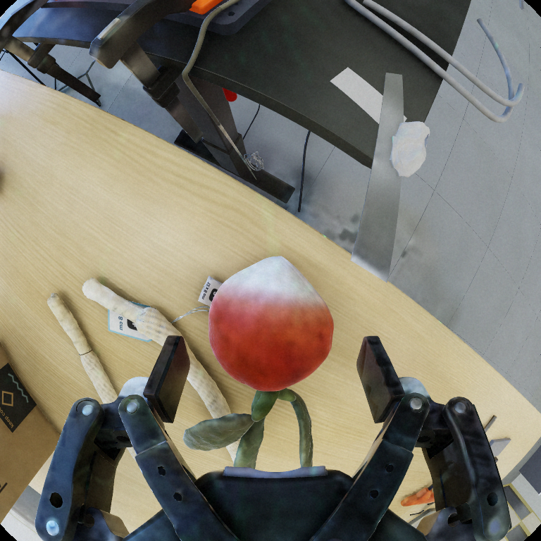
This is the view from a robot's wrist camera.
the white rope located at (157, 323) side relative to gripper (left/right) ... left
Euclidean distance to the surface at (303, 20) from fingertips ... 21.8 cm
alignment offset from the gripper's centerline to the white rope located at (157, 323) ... left: 8.6 cm, then down: 2.9 cm
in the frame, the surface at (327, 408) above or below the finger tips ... below
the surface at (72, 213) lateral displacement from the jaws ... left: 17.2 cm
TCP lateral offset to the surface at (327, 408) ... right: 5.2 cm
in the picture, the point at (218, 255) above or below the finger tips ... above
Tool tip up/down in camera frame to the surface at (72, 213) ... up
